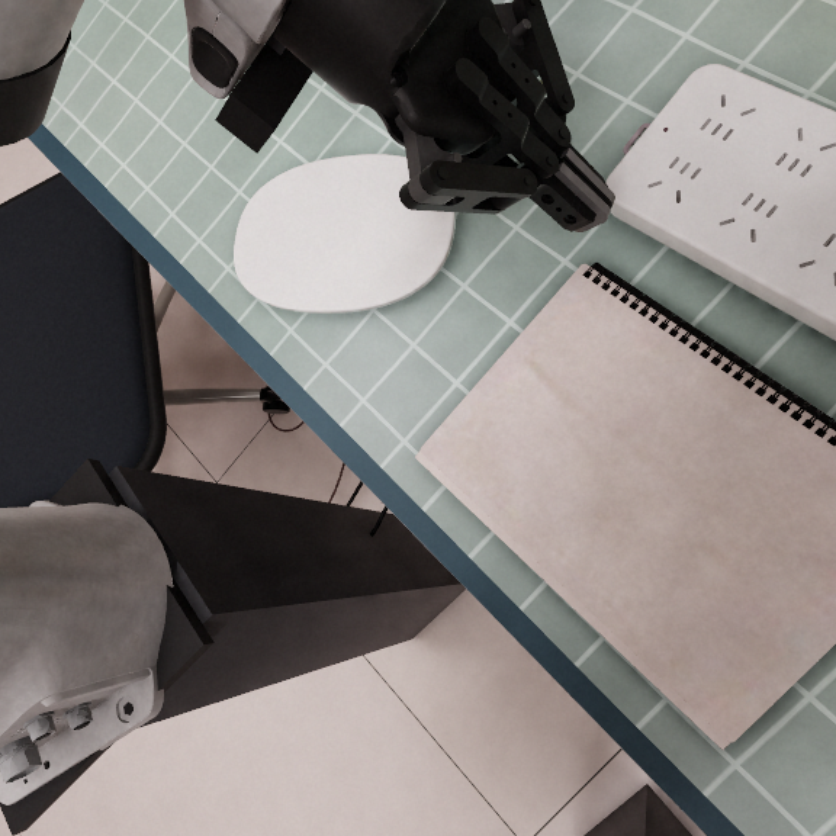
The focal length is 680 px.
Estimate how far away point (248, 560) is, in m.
0.552
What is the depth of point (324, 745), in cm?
114.4
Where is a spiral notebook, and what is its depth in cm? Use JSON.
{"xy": [643, 534], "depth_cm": 34.4}
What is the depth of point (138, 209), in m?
0.548
